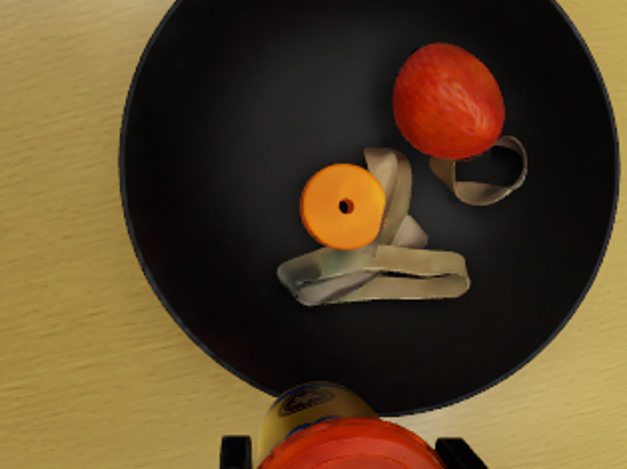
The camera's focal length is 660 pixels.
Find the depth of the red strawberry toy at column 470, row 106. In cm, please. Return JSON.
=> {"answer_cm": 22.9}
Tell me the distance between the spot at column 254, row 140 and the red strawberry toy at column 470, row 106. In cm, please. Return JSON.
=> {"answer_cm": 8.7}
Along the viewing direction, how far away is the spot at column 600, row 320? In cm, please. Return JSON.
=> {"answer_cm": 29.5}
